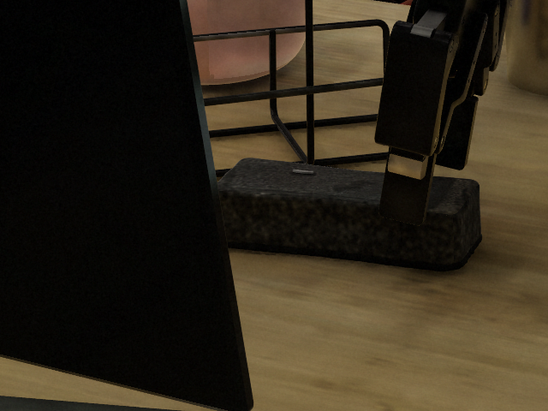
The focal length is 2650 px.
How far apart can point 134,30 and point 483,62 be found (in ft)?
1.354

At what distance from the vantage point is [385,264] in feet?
4.143

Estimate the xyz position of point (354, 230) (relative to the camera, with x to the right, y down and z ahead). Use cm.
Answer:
(3.8, 1.2, 126.5)

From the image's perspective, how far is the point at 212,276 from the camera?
923 millimetres

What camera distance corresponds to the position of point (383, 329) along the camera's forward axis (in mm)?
1195

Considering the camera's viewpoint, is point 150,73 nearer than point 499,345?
Yes

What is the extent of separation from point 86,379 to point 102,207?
0.232 metres

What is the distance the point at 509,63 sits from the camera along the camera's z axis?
1510mm

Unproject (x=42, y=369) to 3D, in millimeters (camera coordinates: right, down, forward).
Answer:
(-102, 72, 1163)

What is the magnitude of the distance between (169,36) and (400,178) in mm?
367

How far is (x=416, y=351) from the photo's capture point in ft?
3.845

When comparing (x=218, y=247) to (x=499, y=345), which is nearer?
(x=218, y=247)

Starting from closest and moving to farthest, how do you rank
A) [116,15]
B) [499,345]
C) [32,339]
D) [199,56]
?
[116,15] → [32,339] → [499,345] → [199,56]

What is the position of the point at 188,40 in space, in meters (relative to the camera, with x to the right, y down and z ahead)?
(-0.028, -0.055, 0.876)

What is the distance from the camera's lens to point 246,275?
1.258m

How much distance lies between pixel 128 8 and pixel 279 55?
640 millimetres

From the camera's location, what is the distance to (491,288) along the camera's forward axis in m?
1.235

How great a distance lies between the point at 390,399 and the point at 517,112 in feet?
1.229

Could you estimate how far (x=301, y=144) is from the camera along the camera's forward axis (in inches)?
56.14

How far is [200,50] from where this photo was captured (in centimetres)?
149.2

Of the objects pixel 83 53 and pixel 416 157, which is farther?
pixel 416 157

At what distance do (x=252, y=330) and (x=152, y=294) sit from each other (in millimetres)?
257

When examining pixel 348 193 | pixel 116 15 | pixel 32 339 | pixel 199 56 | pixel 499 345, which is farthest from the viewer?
pixel 199 56
